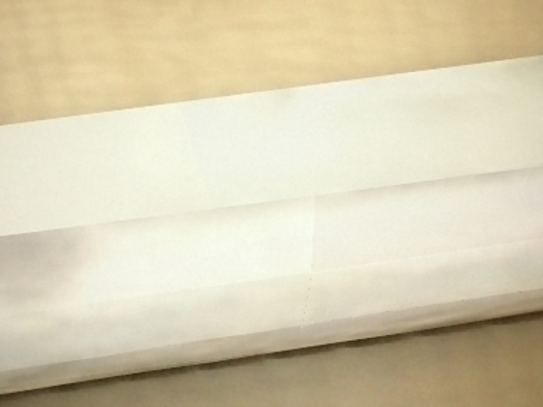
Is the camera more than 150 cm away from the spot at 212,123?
no
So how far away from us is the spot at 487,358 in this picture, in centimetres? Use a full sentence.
Seen from the camera, the spot at 487,358 lies at a depth of 57.7 cm.
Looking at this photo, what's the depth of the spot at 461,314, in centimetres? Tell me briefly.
The depth of the spot at 461,314 is 55.7 cm.
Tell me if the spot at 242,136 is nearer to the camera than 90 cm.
yes
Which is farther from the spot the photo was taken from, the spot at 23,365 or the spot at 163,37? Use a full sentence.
Of the spot at 23,365 and the spot at 163,37, the more distant from the viewpoint is the spot at 163,37.
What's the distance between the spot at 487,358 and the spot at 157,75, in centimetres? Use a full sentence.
A straight line from the spot at 487,358 to the spot at 157,75 would be 13.0 cm long.
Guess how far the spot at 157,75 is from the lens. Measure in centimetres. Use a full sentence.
The z-distance from the camera to the spot at 157,75 is 64.5 cm.
